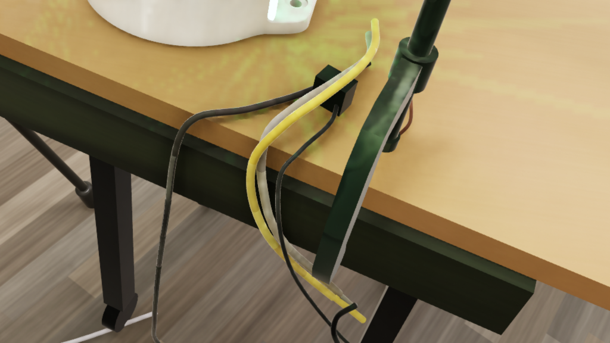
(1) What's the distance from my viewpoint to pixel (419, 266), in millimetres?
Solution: About 410 mm
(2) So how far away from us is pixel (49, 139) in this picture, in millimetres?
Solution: About 1377 mm
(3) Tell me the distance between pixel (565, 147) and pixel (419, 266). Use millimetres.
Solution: About 125 mm
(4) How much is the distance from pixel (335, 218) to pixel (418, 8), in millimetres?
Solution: About 223 mm
